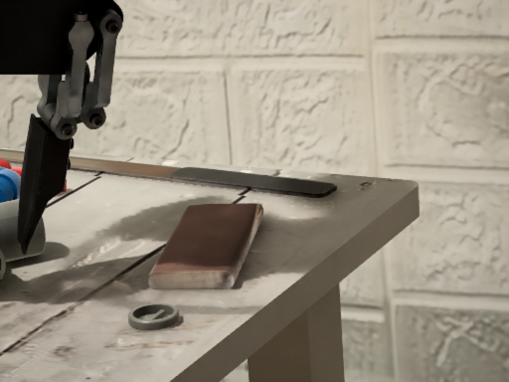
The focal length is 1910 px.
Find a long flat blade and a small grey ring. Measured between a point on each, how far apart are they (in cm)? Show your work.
Long flat blade: pixel (314, 190), depth ≈ 92.5 cm
Small grey ring: pixel (152, 321), depth ≈ 77.0 cm
Gap across the image ≈ 8.8 cm
Depth gap = 92.5 − 77.0 = 15.5 cm
Straight-line distance = √(gap across the image² + depth gap²) = √(8.8² + 15.5²) = 17.8 cm
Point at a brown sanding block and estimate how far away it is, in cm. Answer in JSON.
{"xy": [223, 229], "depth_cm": 86.2}
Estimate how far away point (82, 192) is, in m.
0.96
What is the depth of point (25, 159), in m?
0.82
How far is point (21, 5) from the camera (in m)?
0.76
